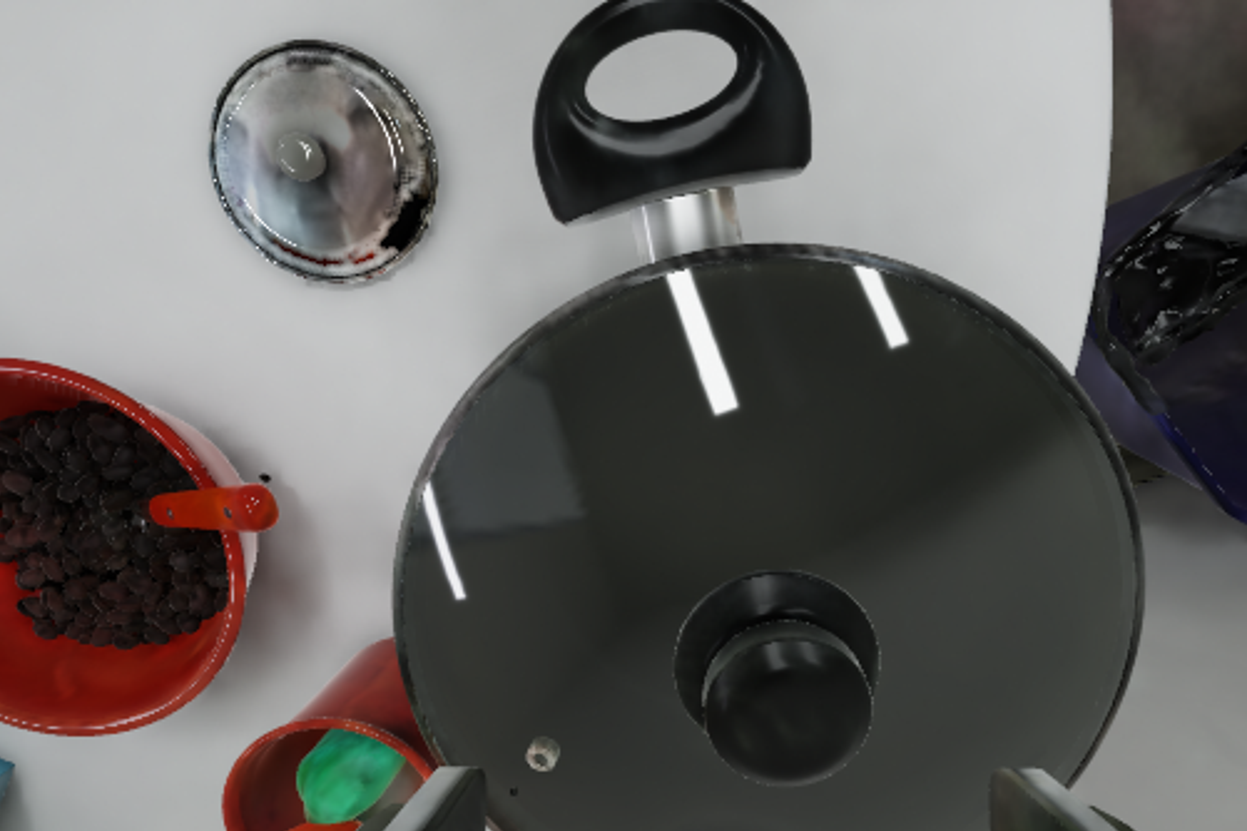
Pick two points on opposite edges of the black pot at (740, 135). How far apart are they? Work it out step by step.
Physical span ≈ 7.9 cm
Edges: (533, 133), (811, 133)
Span in pixels = 811 - 533 = 278 px
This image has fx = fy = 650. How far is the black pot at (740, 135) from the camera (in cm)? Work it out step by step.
Distance from the camera = focal length * physical span / span in pixels = 650 * 7.9 / 278 = 18.5 cm
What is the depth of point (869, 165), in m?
0.285
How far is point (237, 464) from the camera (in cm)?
31.4
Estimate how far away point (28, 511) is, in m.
0.297
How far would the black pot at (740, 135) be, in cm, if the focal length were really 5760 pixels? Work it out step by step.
Distance from the camera = focal length * physical span / span in pixels = 5760 * 7.9 / 278 = 163.7 cm
